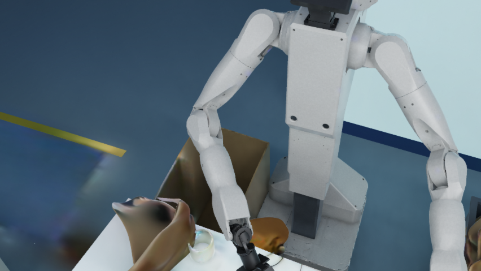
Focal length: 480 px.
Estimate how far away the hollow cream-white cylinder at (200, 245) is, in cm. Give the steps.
Actual size ≈ 12.0 cm
Opposite edges: (199, 229), (202, 263)
Apparent size = √((202 − 199)² + (263 − 229)²) = 34 px
Distance = focal length × actual size ÷ apparent size = 480 × 12.0 ÷ 34 = 169.4 cm
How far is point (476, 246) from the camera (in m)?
2.032
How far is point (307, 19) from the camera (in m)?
1.467
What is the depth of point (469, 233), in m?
2.084
